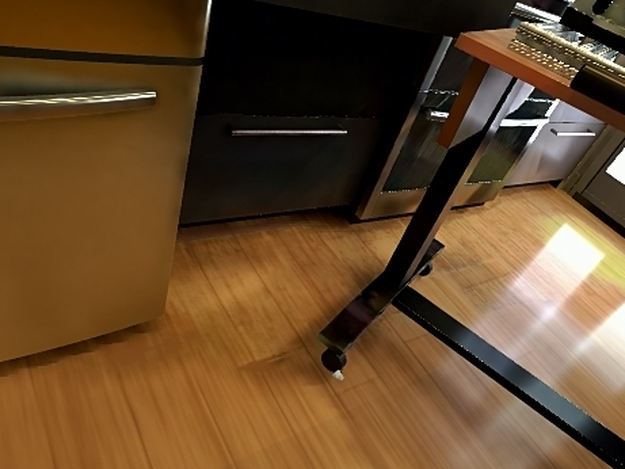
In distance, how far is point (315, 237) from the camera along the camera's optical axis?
58.61 inches

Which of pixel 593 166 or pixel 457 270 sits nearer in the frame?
pixel 457 270

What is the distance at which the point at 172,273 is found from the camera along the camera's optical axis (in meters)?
1.202

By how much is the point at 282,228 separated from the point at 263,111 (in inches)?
16.99

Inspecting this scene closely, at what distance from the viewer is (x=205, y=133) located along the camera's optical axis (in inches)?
43.25

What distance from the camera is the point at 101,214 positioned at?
2.521 feet

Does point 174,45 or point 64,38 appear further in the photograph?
point 174,45

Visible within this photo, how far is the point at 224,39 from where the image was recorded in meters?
0.977

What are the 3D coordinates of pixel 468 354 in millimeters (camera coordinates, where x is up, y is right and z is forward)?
(-299, 388, 1143)

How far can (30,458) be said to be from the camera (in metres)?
0.792

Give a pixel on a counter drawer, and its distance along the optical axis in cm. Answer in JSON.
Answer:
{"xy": [327, 170], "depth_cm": 139.4}

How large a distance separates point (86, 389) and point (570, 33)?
1.090 m

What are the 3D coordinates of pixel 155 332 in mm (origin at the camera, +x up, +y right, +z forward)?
(-219, -345, 1051)

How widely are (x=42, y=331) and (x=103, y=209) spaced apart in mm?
281

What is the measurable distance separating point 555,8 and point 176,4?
1.180 metres

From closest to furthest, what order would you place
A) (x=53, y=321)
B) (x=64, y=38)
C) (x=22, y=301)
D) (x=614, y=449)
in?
(x=64, y=38) < (x=22, y=301) < (x=53, y=321) < (x=614, y=449)

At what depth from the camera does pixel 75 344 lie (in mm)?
975

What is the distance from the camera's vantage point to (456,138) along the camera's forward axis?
79.4cm
